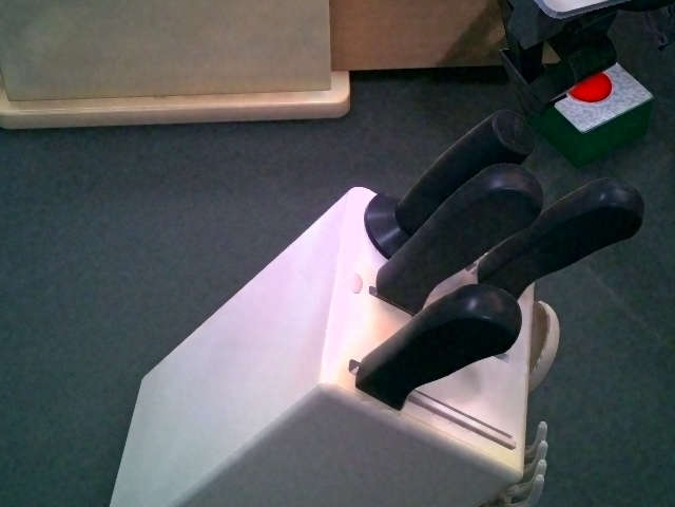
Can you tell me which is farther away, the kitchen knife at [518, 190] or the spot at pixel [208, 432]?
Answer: The spot at pixel [208, 432]
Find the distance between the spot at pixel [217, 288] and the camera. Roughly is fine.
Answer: 22 in
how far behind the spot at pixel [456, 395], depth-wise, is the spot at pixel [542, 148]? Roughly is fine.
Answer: 8 in
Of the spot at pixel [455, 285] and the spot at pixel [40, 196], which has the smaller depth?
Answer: The spot at pixel [455, 285]
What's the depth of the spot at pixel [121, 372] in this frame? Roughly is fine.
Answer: 21 in
